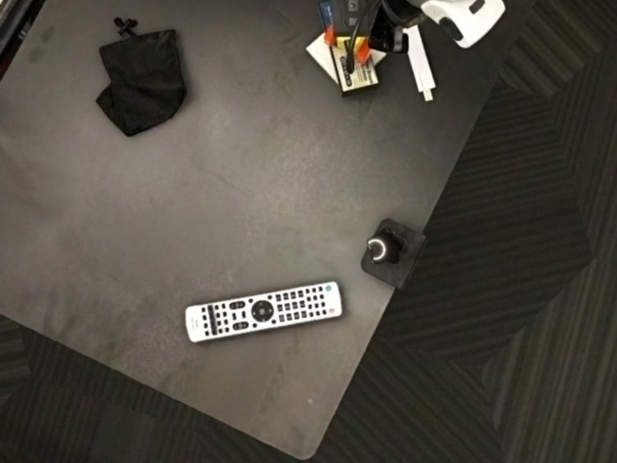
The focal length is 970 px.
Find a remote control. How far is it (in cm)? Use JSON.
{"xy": [229, 309], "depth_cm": 127.2}
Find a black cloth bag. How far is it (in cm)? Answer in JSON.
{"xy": [139, 89], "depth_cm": 129.4}
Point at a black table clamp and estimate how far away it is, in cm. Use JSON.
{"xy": [404, 249], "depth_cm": 127.4}
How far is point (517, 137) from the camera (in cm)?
220.2
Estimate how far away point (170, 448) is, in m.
2.09
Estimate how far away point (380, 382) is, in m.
2.13
